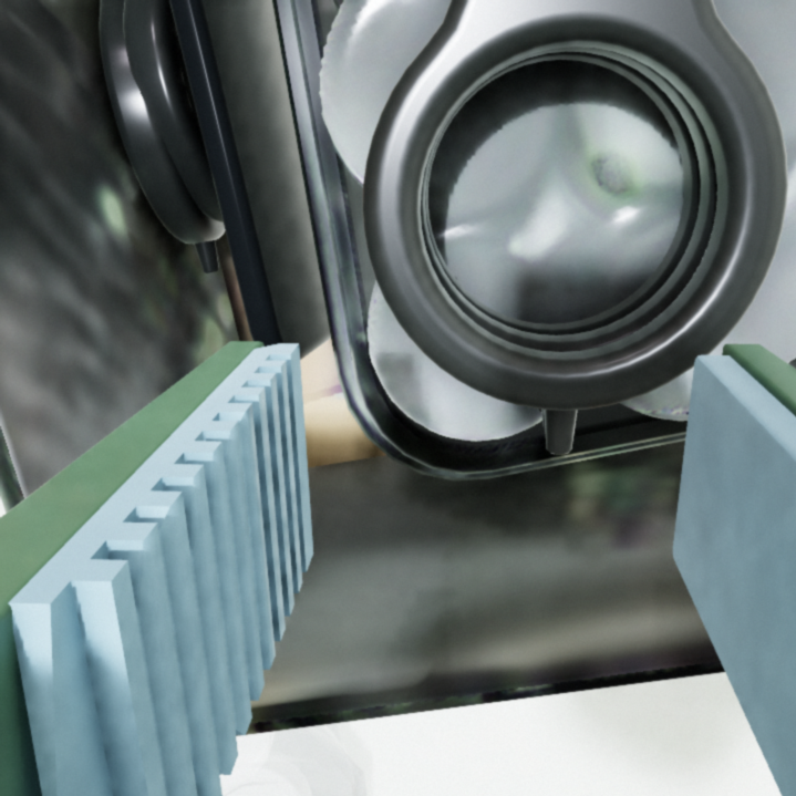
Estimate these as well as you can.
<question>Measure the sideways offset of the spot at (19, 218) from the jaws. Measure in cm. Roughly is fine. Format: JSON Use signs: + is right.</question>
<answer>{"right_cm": -8}</answer>
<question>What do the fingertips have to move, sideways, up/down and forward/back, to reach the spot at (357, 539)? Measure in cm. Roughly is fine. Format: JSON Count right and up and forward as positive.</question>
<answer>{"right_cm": -3, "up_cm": -6, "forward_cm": 9}</answer>
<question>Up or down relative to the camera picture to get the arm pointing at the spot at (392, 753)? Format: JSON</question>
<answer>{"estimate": "down"}</answer>
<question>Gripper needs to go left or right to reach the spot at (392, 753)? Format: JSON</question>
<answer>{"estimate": "left"}</answer>
